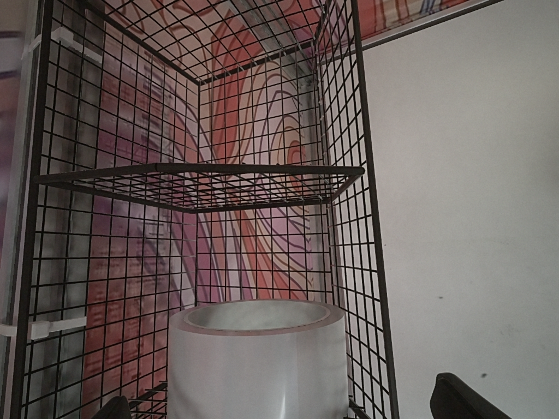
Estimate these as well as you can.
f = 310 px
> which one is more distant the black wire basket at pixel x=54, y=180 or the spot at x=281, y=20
The spot at x=281, y=20, it's more distant.
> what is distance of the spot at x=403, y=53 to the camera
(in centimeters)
45.6 centimeters from the camera.
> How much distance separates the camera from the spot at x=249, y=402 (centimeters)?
Maybe 12.3 centimeters.
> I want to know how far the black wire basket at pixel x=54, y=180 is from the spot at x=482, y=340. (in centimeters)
About 44.4 centimeters apart.
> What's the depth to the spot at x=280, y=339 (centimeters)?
About 12.7 centimeters.
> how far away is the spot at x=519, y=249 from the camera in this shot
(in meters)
Roughly 0.362 meters.
